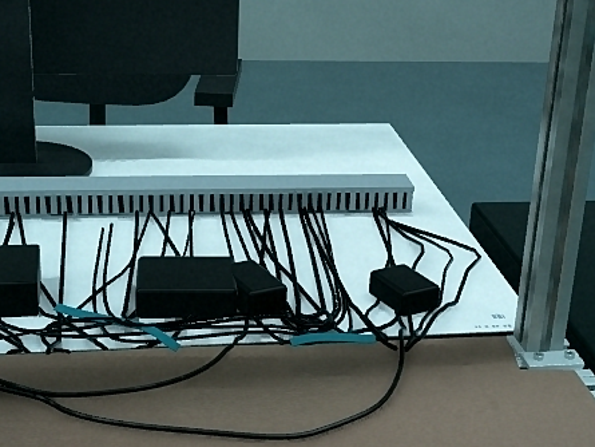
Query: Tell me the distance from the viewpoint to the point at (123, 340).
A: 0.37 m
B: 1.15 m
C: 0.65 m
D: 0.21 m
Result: B
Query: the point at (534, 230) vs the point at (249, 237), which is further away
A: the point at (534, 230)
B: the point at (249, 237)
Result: B
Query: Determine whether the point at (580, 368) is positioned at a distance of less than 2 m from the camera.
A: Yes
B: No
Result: A
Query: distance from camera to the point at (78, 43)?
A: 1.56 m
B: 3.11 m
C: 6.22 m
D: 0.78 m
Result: A
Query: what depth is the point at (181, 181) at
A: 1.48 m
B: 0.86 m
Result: A
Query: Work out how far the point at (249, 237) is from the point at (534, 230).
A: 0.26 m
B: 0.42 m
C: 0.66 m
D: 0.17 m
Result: B
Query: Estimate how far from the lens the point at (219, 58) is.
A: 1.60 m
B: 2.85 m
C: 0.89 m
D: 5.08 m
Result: A
